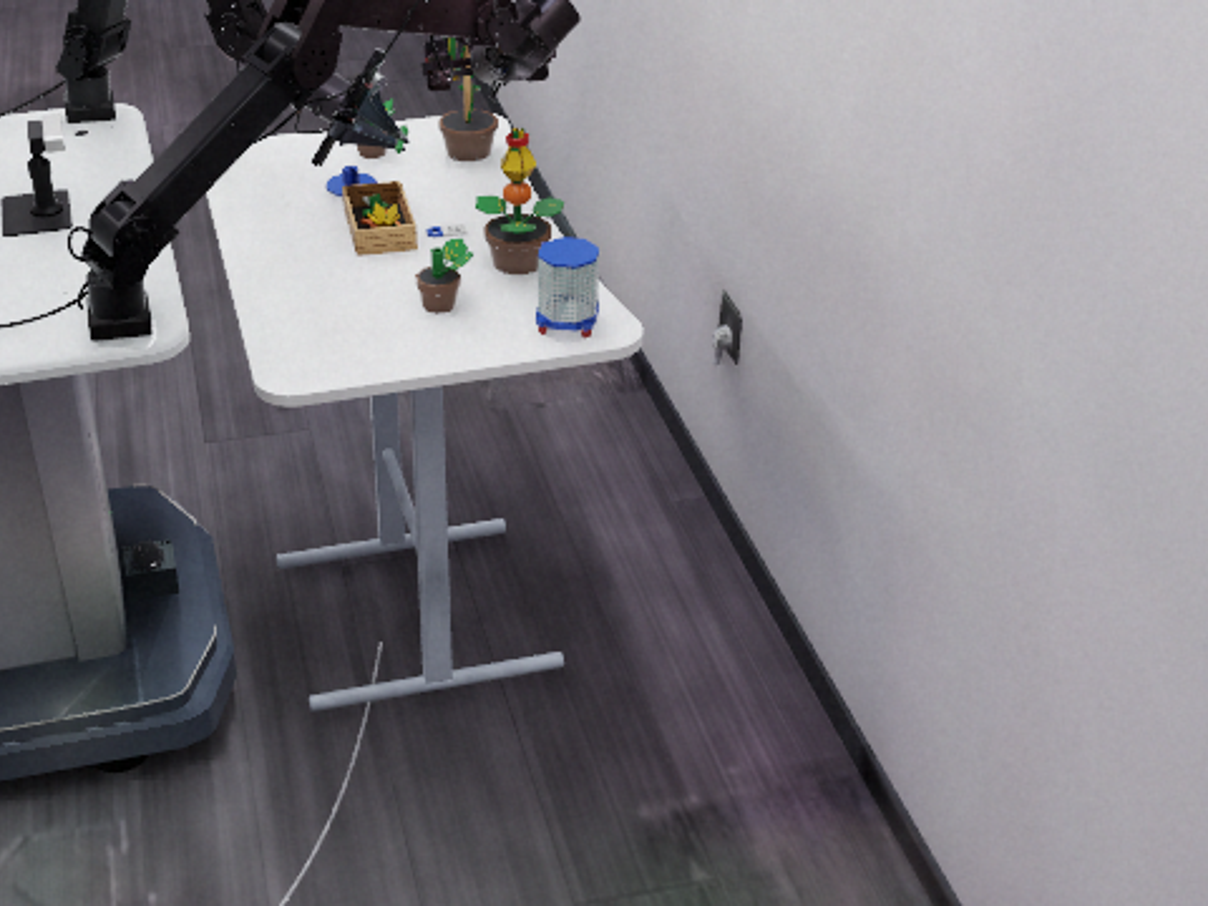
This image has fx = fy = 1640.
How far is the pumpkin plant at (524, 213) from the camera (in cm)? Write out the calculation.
Real span ≈ 9.4 cm
Endpoints: (482, 196), (550, 224)
Span in pixels = √((550 - 482)² + (224 - 196)²) = 74 px
Depth = focal length · real span / span in pixels = 1640 · 9.4 / 74 = 208.3 cm
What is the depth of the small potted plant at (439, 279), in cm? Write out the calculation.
Real span ≈ 9.4 cm
Endpoints: (429, 311), (452, 239)
Span in pixels = √((452 - 429)² + (311 - 239)²) = 76 px
Depth = focal length · real span / span in pixels = 1640 · 9.4 / 76 = 202.8 cm
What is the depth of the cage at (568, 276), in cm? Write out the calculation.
Real span ≈ 10.9 cm
Endpoints: (566, 329), (570, 237)
Span in pixels = √((570 - 566)² + (329 - 237)²) = 92 px
Depth = focal length · real span / span in pixels = 1640 · 10.9 / 92 = 194.3 cm
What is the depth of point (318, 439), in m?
2.960
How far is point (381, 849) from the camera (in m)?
2.161
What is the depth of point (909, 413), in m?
1.962
